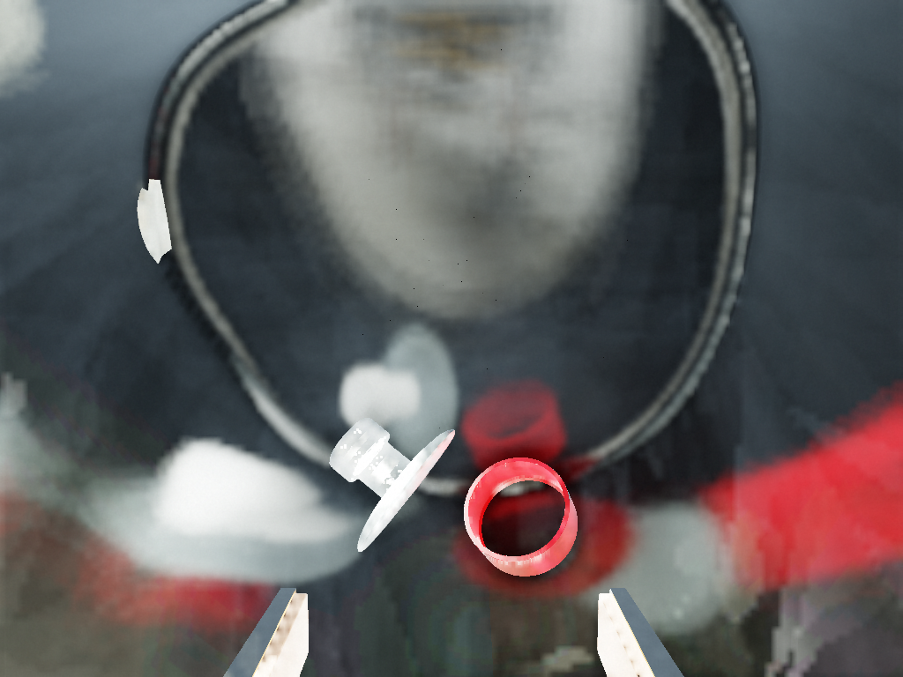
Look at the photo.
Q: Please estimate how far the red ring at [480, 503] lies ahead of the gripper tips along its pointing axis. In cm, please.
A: Around 17.3 centimetres forward.
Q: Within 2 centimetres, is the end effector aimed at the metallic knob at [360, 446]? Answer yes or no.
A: no
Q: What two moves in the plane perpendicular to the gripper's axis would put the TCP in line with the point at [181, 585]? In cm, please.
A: It's 9.8 centimetres left and 2.8 centimetres down in the gripper's frame.
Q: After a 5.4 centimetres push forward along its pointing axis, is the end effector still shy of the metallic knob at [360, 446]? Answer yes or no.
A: yes
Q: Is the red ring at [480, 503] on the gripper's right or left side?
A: Easy: right.
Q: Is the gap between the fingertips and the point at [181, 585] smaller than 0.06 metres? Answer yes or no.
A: no
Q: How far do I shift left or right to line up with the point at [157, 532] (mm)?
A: Roughly 103 millimetres left for the point at [157, 532].
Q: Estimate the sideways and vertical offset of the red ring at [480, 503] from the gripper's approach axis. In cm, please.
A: Move 1.4 centimetres right and 3.4 centimetres down.
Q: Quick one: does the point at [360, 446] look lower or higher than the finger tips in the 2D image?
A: In the 2D image, the point at [360, 446] appears higher than the finger tips.
